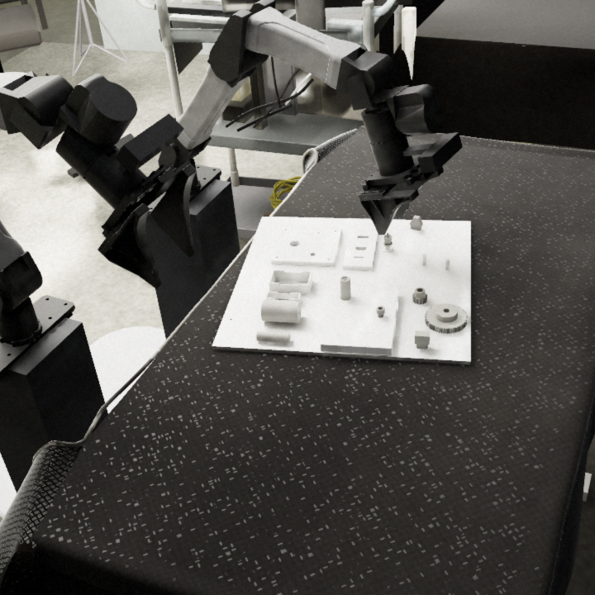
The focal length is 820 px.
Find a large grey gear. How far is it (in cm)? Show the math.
Position in the image: (436, 318)
Edge pixels: (424, 318), (467, 318)
Size in pixels = 467 − 424 = 43 px
Physical size ≈ 6.3 cm
Distance from the camera = focal length × physical size ÷ size in pixels = 820 × 6.3 ÷ 43 = 120.1 cm
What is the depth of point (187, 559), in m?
0.949
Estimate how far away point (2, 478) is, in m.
1.760
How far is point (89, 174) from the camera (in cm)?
98.5
